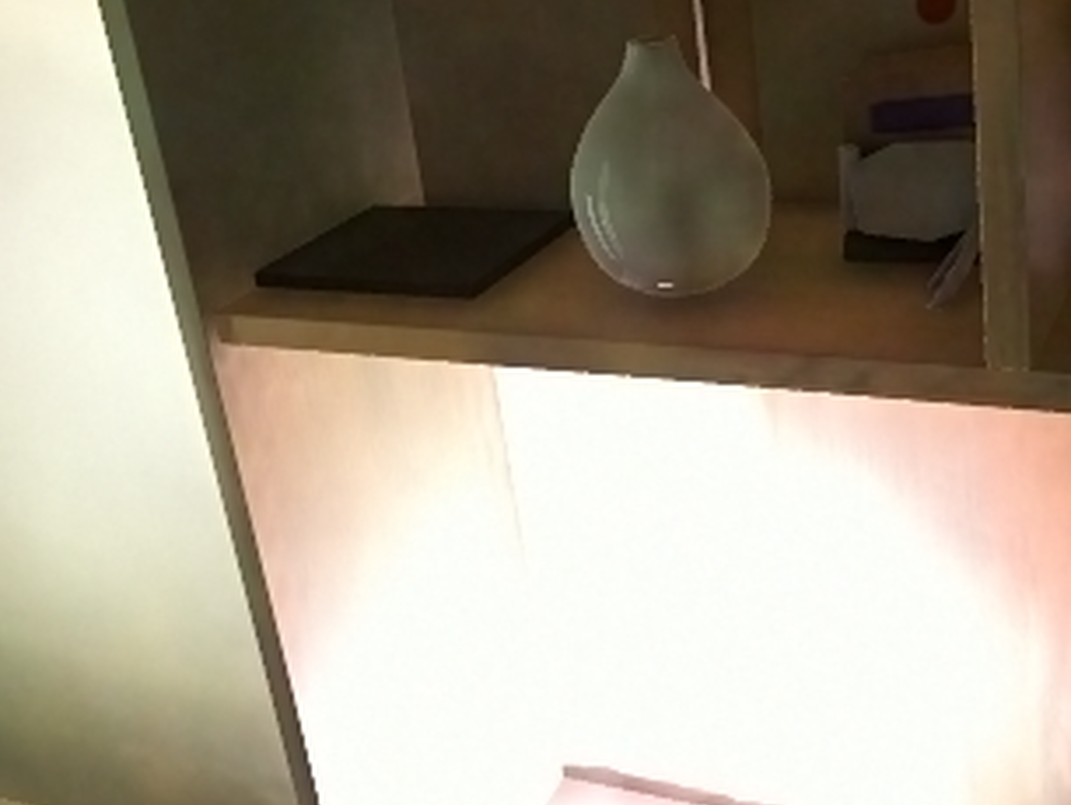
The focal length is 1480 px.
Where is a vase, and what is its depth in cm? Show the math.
Position in the image: (631, 187)
Opposite edges: (601, 105), (734, 278)
Size in the image = sqrt((734 - 601)^2 + (278 - 105)^2) = 218 px
Real size: about 9.9 cm
Depth = focal length * real size / size in the image = 1480 * 9.9 / 218 = 67.2 cm
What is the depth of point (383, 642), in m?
0.89
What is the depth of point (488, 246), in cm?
76.1
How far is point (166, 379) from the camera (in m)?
1.17
